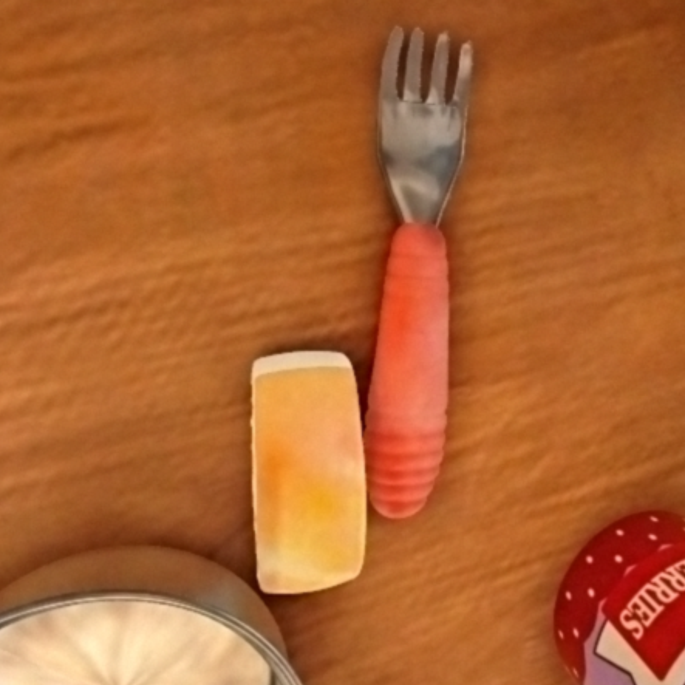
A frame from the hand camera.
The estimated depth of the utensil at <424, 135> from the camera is 14.4 cm.
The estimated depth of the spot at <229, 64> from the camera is 13.5 cm.
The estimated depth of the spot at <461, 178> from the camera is 15.1 cm.
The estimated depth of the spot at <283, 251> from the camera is 14.9 cm.
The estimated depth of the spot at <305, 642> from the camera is 17.7 cm.
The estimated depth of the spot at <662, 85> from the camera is 15.3 cm.
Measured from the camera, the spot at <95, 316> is 14.6 cm away.
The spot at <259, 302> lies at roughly 15.2 cm from the camera.
